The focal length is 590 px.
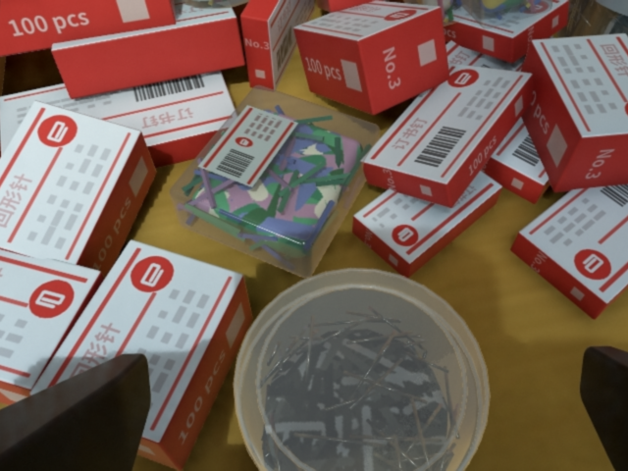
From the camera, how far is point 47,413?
7.7 centimetres

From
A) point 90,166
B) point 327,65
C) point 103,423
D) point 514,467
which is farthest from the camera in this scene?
point 327,65

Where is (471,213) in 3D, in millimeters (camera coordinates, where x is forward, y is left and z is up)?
(209, -57, 8)

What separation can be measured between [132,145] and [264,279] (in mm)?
63

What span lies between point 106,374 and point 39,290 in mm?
92

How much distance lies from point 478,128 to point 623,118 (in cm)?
4.8

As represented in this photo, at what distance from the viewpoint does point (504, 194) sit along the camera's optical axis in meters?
0.227

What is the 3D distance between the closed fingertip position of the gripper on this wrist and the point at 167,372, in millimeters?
69

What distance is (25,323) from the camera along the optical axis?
0.166 meters

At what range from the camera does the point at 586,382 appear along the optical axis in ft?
0.343

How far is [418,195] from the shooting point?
20.7 centimetres

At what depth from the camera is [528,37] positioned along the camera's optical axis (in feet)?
0.789

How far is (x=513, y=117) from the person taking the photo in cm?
21.6

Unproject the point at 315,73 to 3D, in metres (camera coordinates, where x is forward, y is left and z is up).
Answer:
(0.248, -0.001, 0.069)

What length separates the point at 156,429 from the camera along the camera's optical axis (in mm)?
148

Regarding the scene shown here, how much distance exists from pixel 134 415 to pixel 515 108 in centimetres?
17.5

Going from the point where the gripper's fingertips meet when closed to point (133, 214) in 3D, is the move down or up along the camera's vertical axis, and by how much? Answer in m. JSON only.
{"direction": "up", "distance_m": 0.034}

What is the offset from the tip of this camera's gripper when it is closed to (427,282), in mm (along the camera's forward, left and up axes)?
(97, -30, 10)

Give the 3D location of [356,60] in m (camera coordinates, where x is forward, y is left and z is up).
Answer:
(0.213, -0.016, 0.064)

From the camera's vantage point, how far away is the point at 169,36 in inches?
9.18

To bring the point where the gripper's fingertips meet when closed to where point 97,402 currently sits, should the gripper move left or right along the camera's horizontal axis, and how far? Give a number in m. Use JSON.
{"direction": "left", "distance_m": 0.041}

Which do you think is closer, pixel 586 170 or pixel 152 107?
pixel 586 170

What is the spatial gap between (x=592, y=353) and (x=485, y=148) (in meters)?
0.116

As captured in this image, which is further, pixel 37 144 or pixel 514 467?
pixel 37 144

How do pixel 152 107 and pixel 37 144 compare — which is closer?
pixel 37 144

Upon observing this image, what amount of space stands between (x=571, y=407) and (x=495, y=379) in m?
0.024

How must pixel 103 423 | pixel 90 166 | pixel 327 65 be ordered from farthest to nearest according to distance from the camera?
1. pixel 327 65
2. pixel 90 166
3. pixel 103 423
